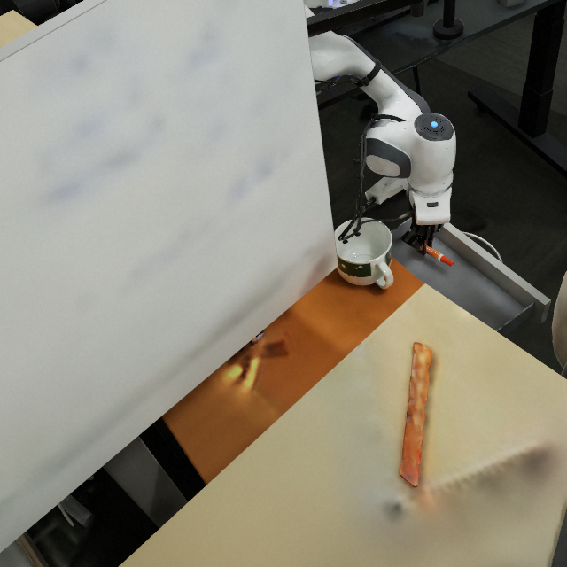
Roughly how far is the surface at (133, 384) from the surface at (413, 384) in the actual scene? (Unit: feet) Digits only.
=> 1.3
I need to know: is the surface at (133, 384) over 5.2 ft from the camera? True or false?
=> False
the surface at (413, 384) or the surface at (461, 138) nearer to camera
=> surface at (413, 384)
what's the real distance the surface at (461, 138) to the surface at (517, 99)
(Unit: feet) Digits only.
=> 1.0
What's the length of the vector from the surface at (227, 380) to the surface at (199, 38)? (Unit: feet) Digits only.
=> 2.3
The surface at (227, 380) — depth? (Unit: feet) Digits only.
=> 4.1
